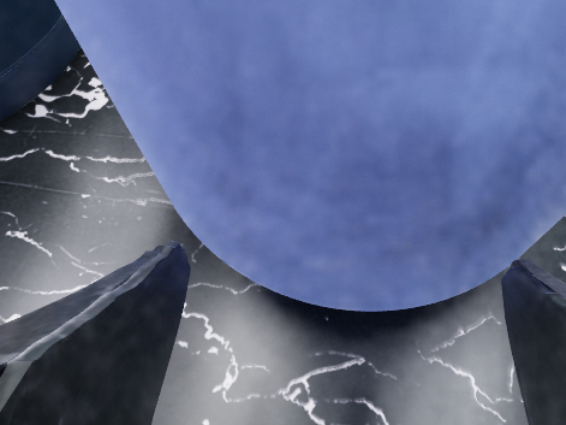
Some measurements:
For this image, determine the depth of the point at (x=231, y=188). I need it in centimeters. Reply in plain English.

About 15.3 cm from the camera.

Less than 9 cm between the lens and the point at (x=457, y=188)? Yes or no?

No

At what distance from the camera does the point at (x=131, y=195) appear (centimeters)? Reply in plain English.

Roughly 30.2 cm from the viewpoint.

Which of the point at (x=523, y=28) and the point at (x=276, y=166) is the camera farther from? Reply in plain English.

The point at (x=276, y=166) is the farther one.

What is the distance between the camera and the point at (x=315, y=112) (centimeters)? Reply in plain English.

Around 10.6 cm.

